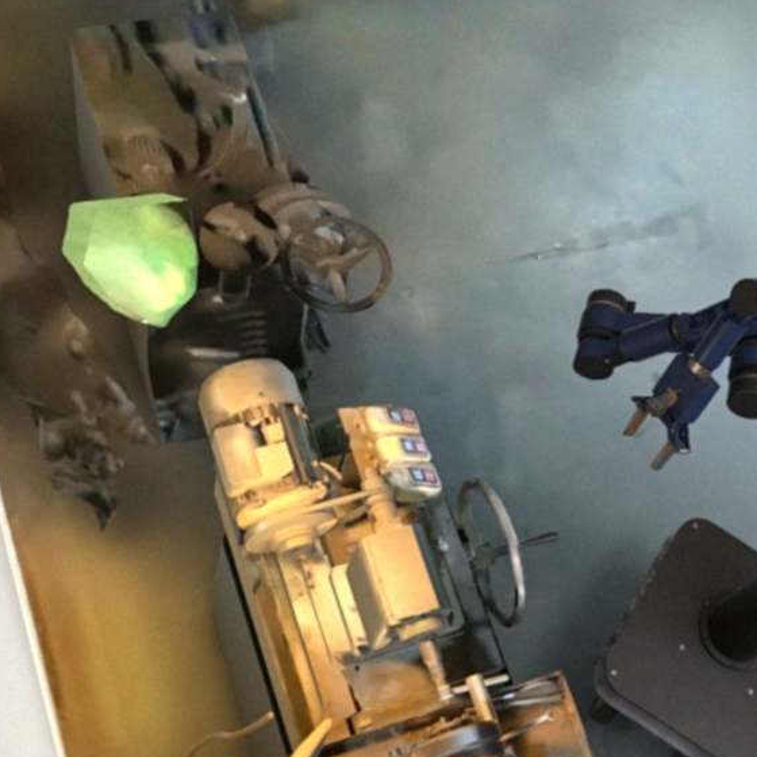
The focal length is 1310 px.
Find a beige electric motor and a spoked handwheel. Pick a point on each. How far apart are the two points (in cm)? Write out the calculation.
Beige electric motor: pixel (280, 521), depth ≈ 227.5 cm
Spoked handwheel: pixel (338, 273), depth ≈ 290.7 cm
Gap across the image ≈ 52.1 cm
Depth gap = 290.7 - 227.5 = 63.2 cm
Total distance = √(gap across the image² + depth gap²) = √(52.1² + 63.2²) = 81.9 cm
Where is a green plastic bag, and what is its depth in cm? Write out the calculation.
Location: (133, 252)
Edge pixels: (69, 260), (197, 260)
Apparent size = 197 - 69 = 128 px
Actual size ≈ 26.1 cm
Distance = focal length × actual size / apparent size = 1310 × 26.1 / 128 = 267.1 cm
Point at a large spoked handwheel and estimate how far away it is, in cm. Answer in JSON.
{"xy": [483, 579], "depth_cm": 273.6}
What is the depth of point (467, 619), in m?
2.520
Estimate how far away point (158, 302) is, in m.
2.668
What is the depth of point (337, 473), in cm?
232.7
